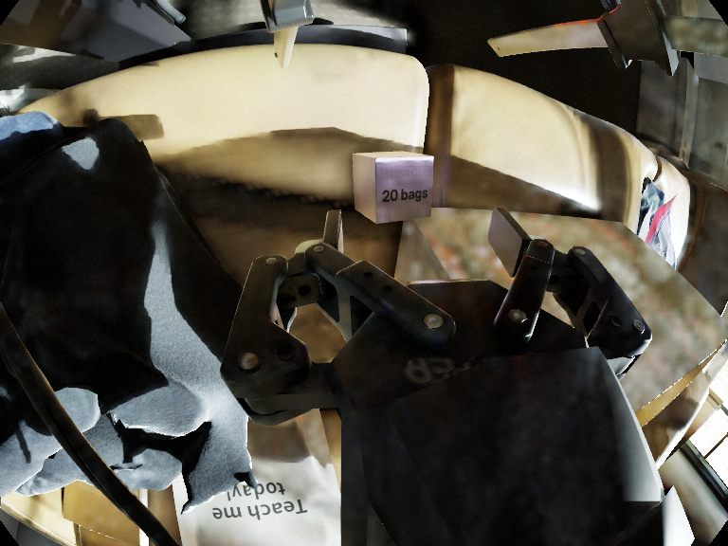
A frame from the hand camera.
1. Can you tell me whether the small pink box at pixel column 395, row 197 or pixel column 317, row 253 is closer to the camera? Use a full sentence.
Of pixel column 317, row 253 and the small pink box at pixel column 395, row 197, the one nearer the lens is pixel column 317, row 253.
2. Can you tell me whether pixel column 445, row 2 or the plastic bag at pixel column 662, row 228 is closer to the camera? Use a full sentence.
Of the plastic bag at pixel column 662, row 228 and pixel column 445, row 2, the one nearer the lens is the plastic bag at pixel column 662, row 228.
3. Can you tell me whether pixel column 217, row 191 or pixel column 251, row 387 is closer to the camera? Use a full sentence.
Of pixel column 251, row 387 and pixel column 217, row 191, the one nearer the lens is pixel column 251, row 387.
